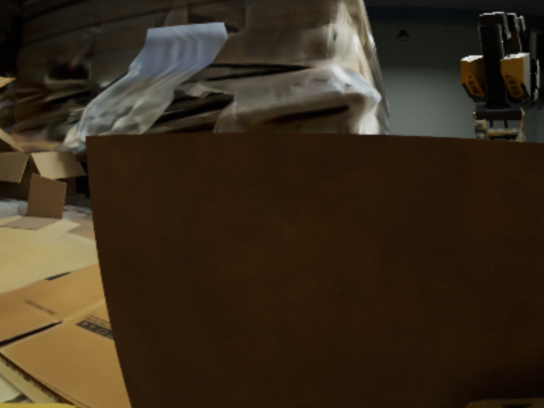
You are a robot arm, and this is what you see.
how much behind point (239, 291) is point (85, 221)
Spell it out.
forty-four inches
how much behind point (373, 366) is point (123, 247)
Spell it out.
two inches
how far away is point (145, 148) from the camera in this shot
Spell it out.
five inches
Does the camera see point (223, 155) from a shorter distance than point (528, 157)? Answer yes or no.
no
